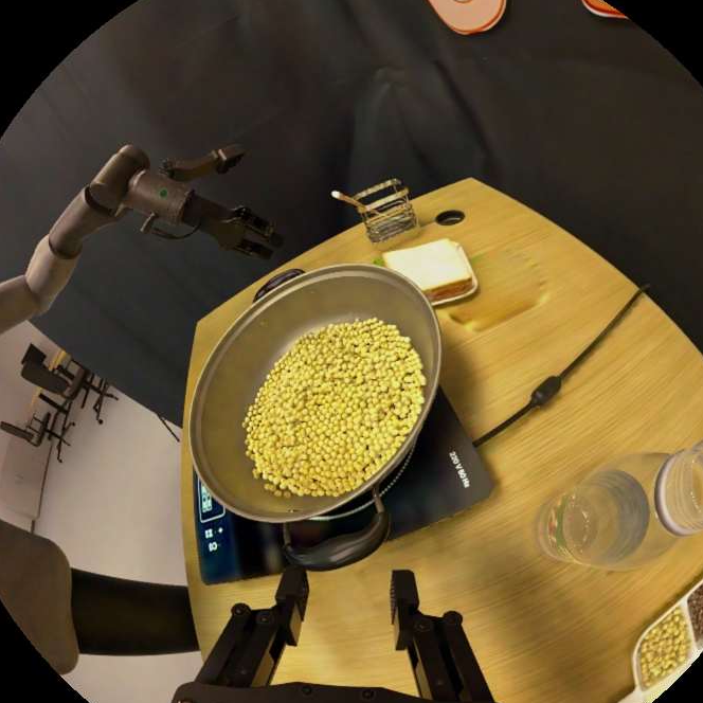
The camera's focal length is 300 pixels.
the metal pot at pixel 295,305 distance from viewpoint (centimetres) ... 38.0
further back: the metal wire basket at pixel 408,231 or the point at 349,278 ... metal wire basket at pixel 408,231
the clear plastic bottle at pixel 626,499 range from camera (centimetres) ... 7.2
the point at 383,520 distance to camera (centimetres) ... 16.8
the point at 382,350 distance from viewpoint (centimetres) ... 33.0
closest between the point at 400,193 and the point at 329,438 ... point at 329,438
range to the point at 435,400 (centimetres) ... 28.2
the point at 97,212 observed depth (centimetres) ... 28.8
